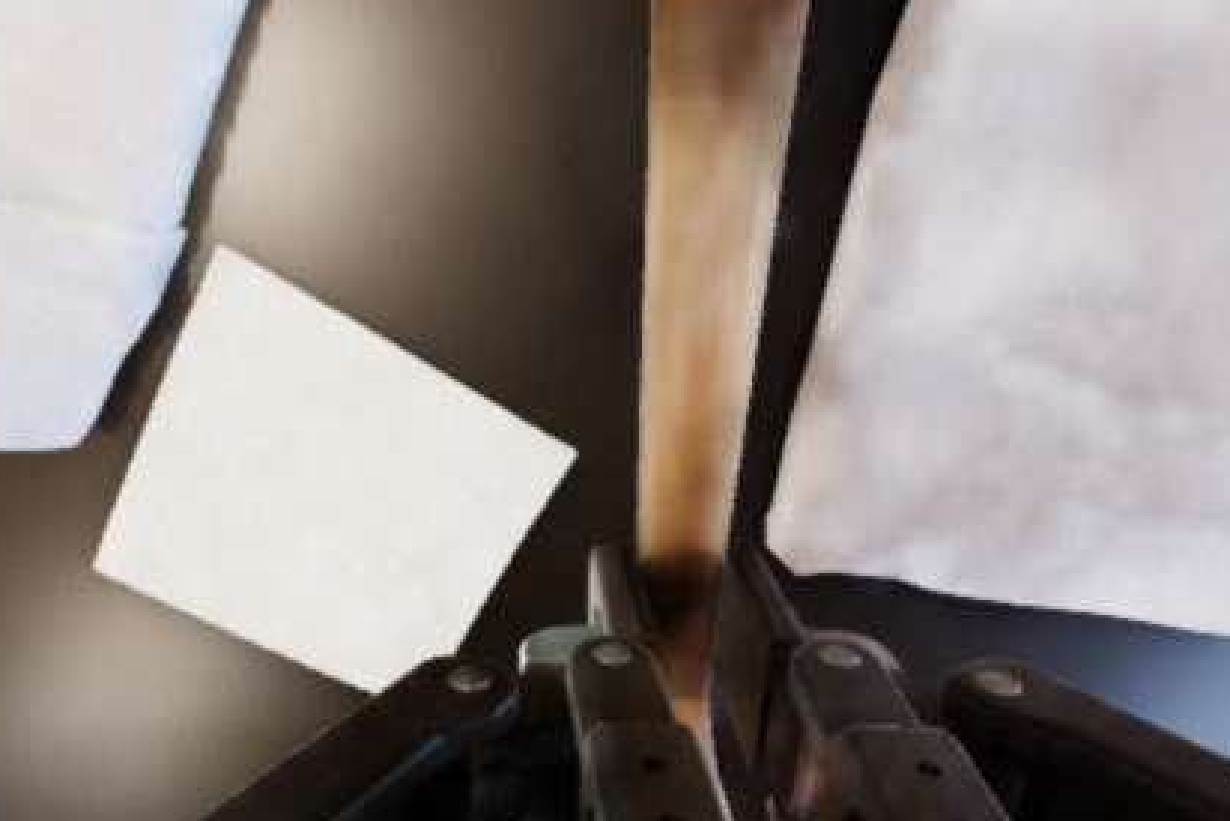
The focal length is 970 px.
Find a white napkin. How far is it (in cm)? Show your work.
Position in the image: (371, 473)
Endpoints: (152, 403), (486, 596)
Size in pixels = √((486 − 152)² + (596 − 403)²) = 386 px
Physical size ≈ 16.8 cm
Depth = focal length × physical size ÷ size in pixels = 970 × 16.8 ÷ 386 = 42.2 cm
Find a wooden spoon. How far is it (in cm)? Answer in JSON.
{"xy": [717, 64], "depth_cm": 13.2}
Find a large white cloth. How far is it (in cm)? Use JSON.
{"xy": [1204, 189], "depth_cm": 35.8}
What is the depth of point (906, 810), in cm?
9.2
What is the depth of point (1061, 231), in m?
0.37
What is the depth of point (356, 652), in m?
0.46
